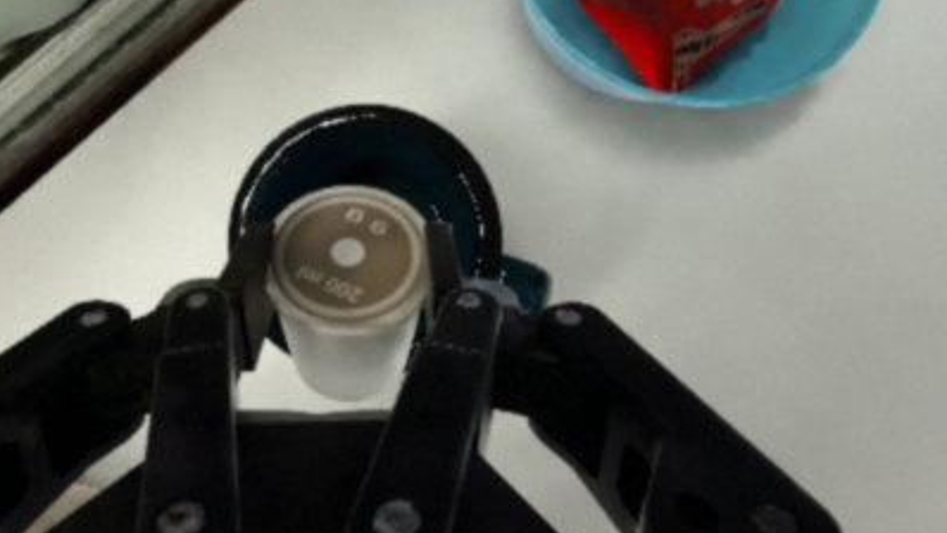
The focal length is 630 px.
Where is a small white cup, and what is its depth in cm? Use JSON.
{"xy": [346, 234], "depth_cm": 16.7}
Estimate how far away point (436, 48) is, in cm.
35.0
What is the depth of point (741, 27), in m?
0.30
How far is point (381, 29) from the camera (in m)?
0.35
